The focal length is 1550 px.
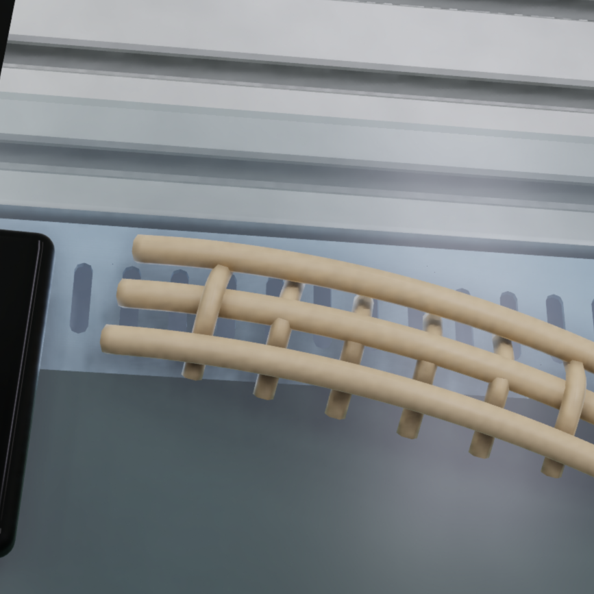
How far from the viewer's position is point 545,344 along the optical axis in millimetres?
336

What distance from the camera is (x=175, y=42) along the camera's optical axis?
387mm

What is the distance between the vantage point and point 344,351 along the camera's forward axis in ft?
1.08

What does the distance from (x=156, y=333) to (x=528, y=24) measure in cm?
14.1

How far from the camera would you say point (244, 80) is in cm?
39.5

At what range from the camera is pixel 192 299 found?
1.093ft

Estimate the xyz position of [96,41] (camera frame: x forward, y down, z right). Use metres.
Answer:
(0.385, -0.063, -0.050)

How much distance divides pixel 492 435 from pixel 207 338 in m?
0.06

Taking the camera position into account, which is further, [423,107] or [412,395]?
[423,107]

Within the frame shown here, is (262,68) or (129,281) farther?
(262,68)

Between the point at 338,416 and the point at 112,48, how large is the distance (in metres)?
0.12

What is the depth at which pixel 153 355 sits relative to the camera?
0.33 m

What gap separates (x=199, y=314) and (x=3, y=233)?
47mm

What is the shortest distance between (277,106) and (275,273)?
6.1cm

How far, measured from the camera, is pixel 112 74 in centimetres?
39.1

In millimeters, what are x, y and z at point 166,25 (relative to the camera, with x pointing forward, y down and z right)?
(390, -68, -33)

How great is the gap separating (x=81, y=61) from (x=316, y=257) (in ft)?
0.31

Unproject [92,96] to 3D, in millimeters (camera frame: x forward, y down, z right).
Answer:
(376, -49, -50)

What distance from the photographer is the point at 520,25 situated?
404 mm

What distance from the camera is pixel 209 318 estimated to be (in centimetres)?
32.9

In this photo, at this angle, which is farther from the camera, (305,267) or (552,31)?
(552,31)
